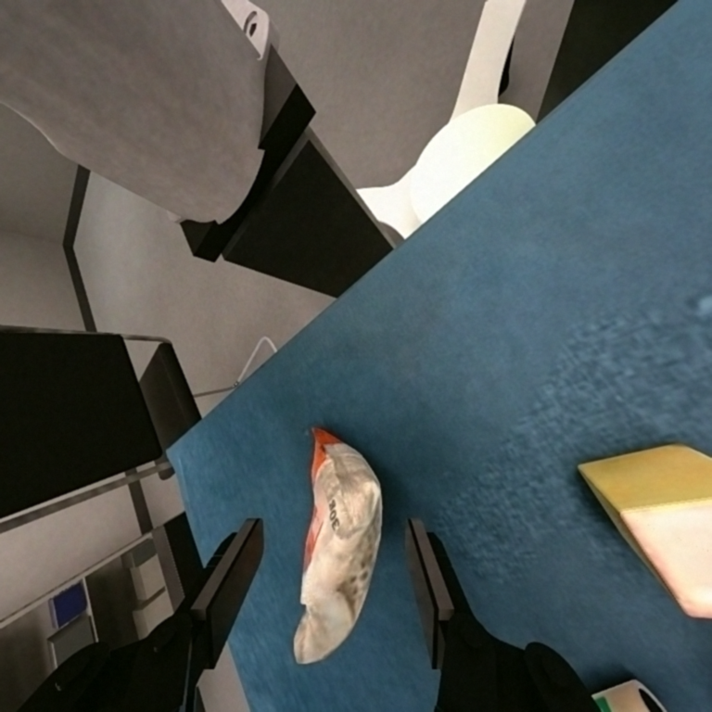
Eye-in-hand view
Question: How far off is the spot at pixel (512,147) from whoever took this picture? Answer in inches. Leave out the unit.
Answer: 4.3

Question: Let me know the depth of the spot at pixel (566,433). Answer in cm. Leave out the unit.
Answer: 10.4

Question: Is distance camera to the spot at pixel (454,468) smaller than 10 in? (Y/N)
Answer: Y.

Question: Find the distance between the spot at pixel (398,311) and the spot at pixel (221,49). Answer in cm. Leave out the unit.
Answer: 20.3

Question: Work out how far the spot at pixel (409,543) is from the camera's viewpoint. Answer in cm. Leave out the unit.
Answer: 9.8

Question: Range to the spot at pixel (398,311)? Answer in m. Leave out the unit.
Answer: 0.140

